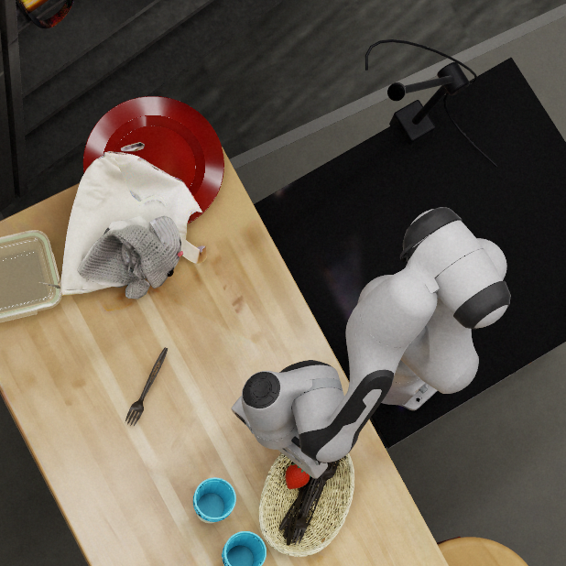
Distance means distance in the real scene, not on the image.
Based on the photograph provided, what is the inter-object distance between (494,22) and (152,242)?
1.626 m

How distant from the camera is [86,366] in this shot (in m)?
4.322

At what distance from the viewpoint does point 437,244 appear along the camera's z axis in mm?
3819

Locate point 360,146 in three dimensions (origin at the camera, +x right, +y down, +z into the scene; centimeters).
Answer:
(15.5, -27.2, 457.5)

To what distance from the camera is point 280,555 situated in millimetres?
4278

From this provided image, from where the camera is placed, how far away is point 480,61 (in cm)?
558.3

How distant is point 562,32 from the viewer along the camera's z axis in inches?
221.29

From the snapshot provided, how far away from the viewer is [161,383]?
432.9 cm

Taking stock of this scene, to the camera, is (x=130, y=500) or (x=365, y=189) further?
(x=365, y=189)

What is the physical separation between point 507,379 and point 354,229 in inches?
39.48

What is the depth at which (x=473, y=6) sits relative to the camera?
18.424 ft

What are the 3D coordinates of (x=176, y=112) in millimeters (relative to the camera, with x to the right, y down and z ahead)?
(-206, -331, 4429)

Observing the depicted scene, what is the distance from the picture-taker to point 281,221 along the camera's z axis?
4529mm

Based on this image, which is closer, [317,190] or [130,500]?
[130,500]

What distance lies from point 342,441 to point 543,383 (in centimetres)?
150.0

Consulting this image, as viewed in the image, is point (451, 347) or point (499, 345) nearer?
point (451, 347)

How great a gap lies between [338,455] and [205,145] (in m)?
0.738

